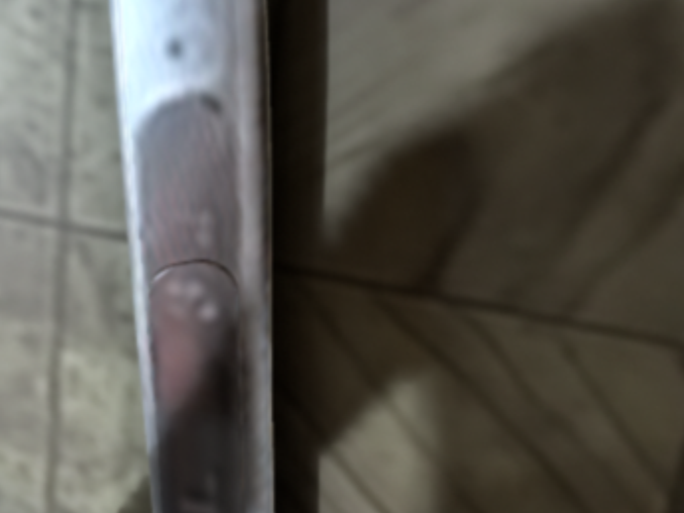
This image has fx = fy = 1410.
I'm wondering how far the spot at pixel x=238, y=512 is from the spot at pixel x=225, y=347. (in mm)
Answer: 20 millimeters.
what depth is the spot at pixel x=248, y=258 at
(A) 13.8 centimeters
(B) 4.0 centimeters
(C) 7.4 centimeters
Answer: A
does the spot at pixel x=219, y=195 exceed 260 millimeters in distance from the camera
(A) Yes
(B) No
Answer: B
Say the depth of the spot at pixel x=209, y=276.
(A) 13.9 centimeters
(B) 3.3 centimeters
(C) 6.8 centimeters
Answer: A
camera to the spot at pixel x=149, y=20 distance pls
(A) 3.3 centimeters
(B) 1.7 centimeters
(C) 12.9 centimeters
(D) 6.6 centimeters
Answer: C
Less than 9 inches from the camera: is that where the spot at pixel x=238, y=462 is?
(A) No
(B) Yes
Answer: B
